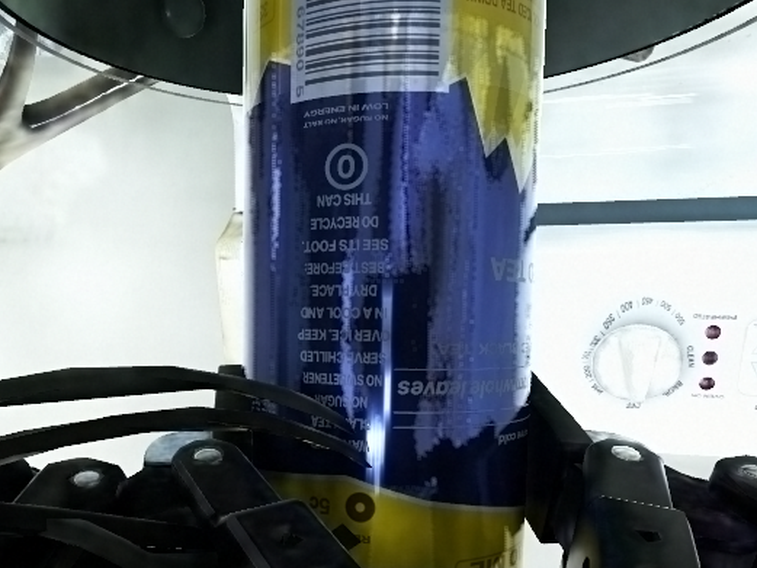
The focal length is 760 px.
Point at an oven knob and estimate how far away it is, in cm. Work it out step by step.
Pixel: (615, 358)
Edges: (619, 328), (656, 394)
Apparent size = √((656 − 619)² + (394 − 328)²) = 76 px
Physical size ≈ 5.1 cm
Depth = focal length × physical size ÷ apparent size = 760 × 5.1 ÷ 76 = 51.0 cm
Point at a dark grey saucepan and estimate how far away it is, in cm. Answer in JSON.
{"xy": [131, 38], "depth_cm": 20.2}
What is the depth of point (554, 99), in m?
0.53
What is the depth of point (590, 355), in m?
0.52
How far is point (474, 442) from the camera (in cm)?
12.9
